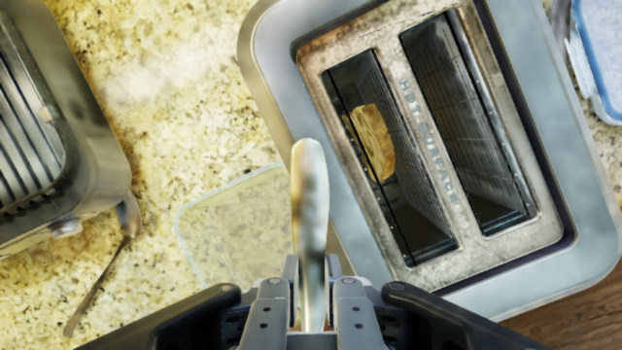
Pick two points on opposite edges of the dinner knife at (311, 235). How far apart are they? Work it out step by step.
Physical span ~ 1.8 cm
Edges: (292, 235), (326, 235)
Apparent span = 326 - 292 = 34 px
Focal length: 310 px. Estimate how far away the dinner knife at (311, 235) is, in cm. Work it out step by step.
Depth = focal length * physical span / apparent span = 310 * 1.8 / 34 = 16.4 cm
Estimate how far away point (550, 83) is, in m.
0.182
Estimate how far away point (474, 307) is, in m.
0.201
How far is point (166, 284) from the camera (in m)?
0.426
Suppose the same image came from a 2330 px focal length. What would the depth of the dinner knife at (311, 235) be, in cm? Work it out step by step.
Depth = focal length * physical span / apparent span = 2330 * 1.8 / 34 = 123.4 cm
